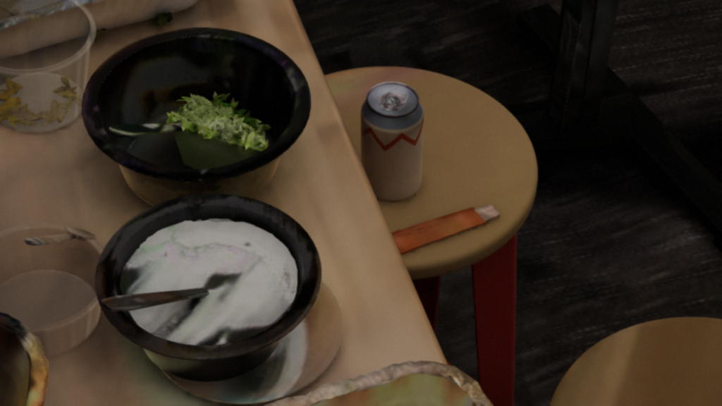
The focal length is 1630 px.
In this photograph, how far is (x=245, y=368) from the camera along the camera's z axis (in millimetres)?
1202

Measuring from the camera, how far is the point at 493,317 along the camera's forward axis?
6.302ft

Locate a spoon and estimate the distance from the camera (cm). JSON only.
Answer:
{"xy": [137, 300], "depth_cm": 113.6}

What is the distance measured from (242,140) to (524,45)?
5.907ft

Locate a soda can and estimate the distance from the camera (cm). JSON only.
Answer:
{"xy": [383, 165], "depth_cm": 173.0}

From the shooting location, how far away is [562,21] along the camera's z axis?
8.811 ft

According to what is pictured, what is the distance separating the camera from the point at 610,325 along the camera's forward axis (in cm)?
256.4

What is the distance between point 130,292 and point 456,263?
0.585 m

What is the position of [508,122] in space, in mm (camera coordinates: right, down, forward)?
(168, -92, 1863)

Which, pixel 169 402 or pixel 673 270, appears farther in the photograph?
pixel 673 270

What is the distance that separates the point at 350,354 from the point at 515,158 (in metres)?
0.634

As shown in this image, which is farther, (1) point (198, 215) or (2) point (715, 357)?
(2) point (715, 357)

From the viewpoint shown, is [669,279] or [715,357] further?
[669,279]

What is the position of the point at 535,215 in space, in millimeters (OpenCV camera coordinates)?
(292, 21, 2734)

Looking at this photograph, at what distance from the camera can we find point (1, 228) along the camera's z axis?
4.306 ft

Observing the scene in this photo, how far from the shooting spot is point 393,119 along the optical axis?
1692 millimetres

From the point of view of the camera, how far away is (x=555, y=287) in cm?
261.8

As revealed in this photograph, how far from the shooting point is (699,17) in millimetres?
3126

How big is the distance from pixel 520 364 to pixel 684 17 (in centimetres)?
94.1
